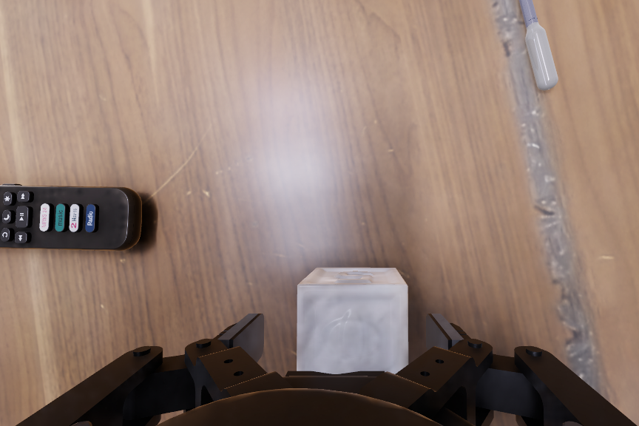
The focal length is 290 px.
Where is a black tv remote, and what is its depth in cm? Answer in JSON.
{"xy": [28, 227], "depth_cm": 17.8}
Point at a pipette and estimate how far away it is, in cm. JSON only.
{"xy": [537, 47], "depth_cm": 18.5}
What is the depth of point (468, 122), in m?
0.194
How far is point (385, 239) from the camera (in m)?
0.193
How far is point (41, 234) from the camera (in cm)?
17.9
